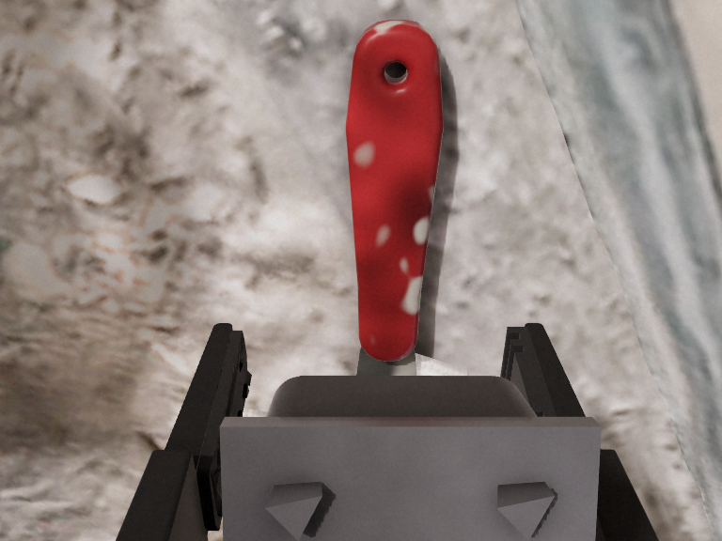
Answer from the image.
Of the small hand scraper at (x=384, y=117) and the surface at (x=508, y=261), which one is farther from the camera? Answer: the surface at (x=508, y=261)
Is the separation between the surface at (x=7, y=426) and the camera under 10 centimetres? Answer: nope
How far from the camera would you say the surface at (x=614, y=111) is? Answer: about 18 centimetres
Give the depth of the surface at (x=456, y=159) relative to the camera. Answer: about 20 centimetres
